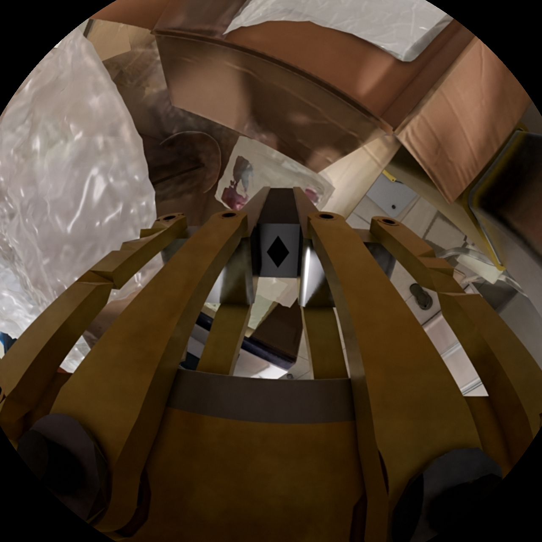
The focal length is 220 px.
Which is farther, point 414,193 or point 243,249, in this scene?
point 414,193

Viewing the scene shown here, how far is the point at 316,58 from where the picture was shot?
130 millimetres

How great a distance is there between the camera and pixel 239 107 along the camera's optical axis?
0.435 ft

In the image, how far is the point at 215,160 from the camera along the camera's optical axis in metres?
0.205

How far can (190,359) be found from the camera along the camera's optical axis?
473 mm

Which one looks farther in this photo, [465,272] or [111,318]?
[465,272]

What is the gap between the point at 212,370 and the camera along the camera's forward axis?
45 mm

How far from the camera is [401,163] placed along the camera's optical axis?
356 mm

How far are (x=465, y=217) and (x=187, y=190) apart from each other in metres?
0.331

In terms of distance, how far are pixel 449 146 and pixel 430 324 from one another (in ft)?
4.665

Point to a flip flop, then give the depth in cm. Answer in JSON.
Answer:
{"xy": [415, 288], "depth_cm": 103.5}

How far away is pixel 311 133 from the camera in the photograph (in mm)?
128

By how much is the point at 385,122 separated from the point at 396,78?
0.396 feet

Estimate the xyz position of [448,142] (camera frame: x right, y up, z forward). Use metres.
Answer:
(0.118, 0.085, 0.090)

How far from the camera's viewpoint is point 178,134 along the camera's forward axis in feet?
0.627

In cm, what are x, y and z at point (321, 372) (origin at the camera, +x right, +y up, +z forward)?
(1.2, -2.3, 4.5)

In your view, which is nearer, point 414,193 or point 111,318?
point 111,318
